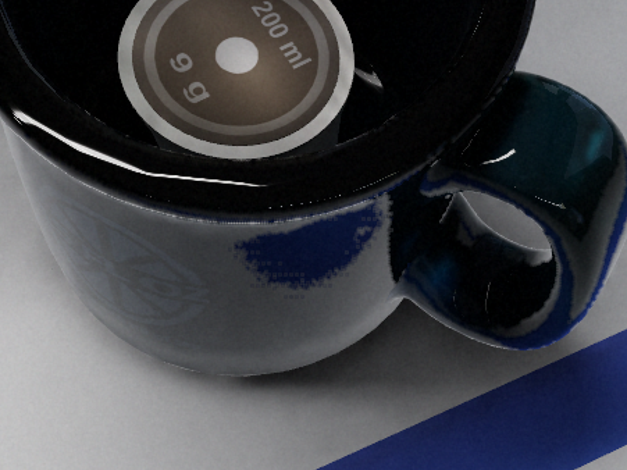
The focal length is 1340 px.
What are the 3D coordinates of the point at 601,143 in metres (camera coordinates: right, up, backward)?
(0.051, 0.016, -0.237)

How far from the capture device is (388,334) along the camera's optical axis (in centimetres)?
30.6

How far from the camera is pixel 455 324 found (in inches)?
11.42

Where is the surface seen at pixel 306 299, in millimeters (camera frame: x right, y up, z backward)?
(-1, -13, -262)

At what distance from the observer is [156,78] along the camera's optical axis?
0.262m

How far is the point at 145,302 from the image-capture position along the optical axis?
26.6cm

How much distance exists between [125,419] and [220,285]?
0.058 metres

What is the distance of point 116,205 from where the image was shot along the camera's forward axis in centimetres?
22.9

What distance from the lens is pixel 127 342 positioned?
0.299m

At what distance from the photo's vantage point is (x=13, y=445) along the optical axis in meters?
0.289

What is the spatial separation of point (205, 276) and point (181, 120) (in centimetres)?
3.2

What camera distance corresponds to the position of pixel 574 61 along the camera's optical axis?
13.40 inches

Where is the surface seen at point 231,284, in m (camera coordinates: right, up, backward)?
(-0.015, -0.009, -0.250)

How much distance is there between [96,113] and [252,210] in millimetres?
107

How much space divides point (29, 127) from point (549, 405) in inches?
5.53

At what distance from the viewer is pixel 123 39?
0.871 ft
